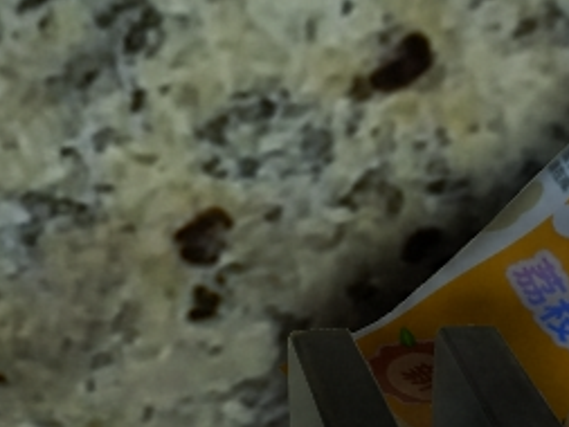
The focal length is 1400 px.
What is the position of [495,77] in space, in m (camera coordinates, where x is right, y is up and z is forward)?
(0.027, 0.017, 0.184)

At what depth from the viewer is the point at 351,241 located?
0.196 meters

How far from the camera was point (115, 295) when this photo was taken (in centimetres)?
19.6

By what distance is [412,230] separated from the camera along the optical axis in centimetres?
19.6

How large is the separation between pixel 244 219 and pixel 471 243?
0.031 metres

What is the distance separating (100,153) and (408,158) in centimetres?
4.1

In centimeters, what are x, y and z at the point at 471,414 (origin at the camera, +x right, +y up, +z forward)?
(2.0, -2.1, 15.2)

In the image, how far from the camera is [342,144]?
0.187 metres

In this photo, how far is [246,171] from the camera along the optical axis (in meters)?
0.187

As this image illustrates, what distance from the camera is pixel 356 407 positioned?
144 millimetres

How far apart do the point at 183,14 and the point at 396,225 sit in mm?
44

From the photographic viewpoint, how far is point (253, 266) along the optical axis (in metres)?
0.196

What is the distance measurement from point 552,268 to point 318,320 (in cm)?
3.6

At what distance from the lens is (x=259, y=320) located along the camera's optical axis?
20.2 centimetres

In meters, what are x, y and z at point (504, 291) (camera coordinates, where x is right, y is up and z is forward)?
(0.028, -0.010, 0.186)

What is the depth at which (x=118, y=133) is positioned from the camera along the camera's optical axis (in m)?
0.182

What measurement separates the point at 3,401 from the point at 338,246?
5.5 cm
